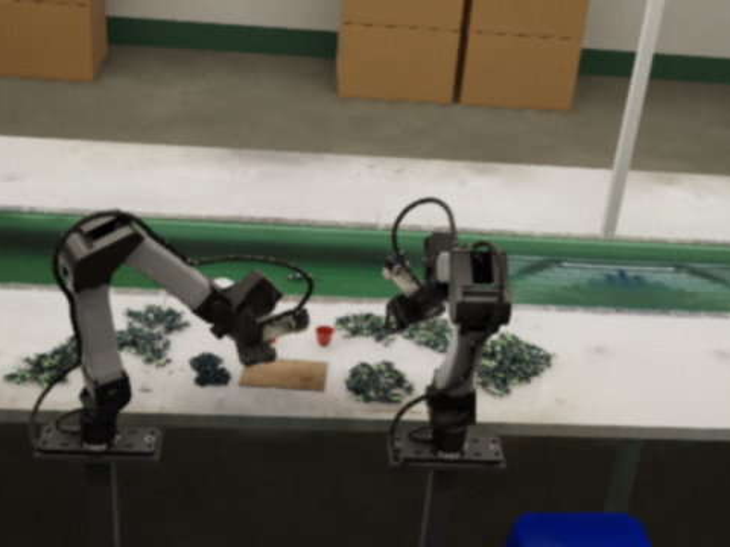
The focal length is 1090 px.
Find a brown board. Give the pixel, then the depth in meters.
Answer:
[263, 377], 2.156 meters

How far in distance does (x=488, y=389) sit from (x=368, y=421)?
0.852 feet

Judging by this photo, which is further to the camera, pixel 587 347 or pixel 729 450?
pixel 729 450

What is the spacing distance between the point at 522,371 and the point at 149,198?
1.106 meters

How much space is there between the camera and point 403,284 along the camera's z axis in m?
2.133

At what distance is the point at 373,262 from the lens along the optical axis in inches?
102.55

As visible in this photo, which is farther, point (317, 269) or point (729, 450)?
point (729, 450)

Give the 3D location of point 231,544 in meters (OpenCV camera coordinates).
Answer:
(-0.335, 0.684, 2.774)

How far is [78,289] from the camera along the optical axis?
1.749m

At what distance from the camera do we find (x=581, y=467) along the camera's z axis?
123.37 inches

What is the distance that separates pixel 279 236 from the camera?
2681 millimetres

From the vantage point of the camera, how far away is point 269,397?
2107mm

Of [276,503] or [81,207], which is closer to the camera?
[81,207]

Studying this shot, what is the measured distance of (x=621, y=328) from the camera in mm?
2417

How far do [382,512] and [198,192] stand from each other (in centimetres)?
97.4

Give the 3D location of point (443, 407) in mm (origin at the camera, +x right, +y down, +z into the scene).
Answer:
(139, 239, 1939)

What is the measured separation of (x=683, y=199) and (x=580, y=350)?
0.908m

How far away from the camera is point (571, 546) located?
7.246 feet
